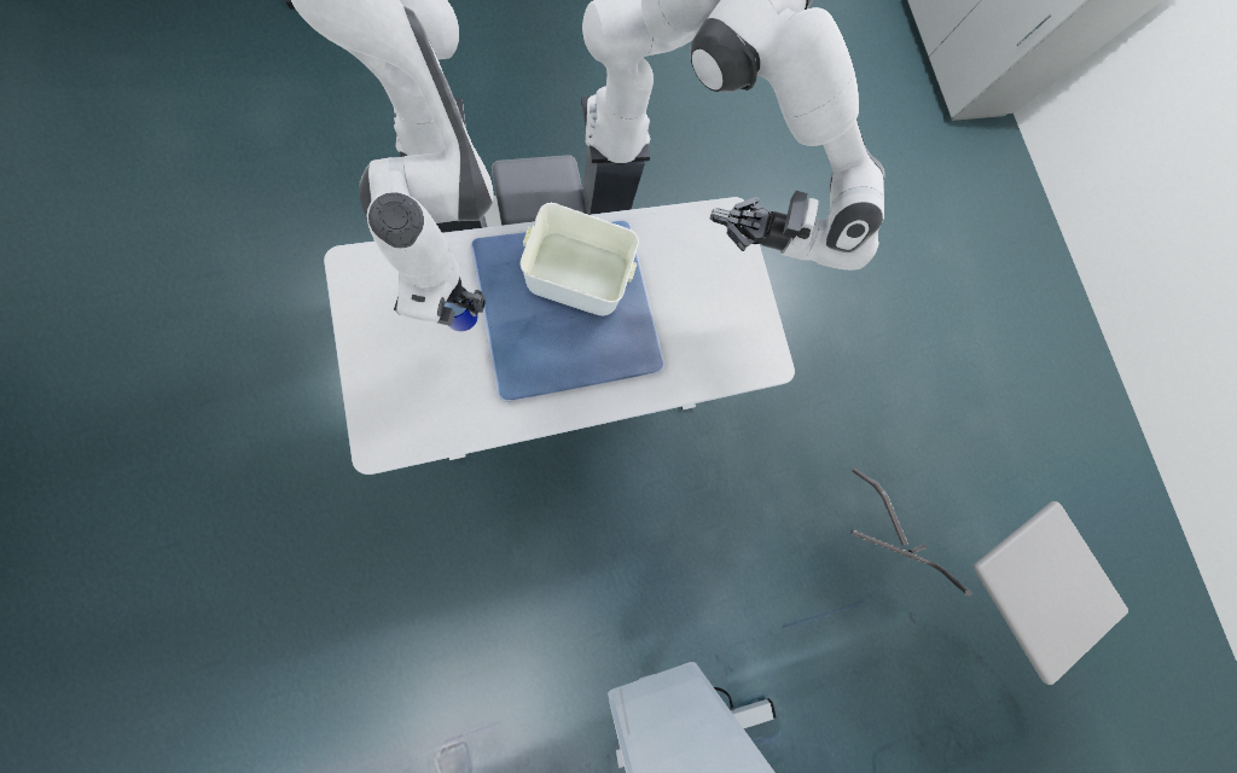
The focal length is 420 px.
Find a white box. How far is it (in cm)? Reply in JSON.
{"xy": [588, 275], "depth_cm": 111.2}
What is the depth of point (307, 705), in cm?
149.8
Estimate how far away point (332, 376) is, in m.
1.71
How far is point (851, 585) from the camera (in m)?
1.88
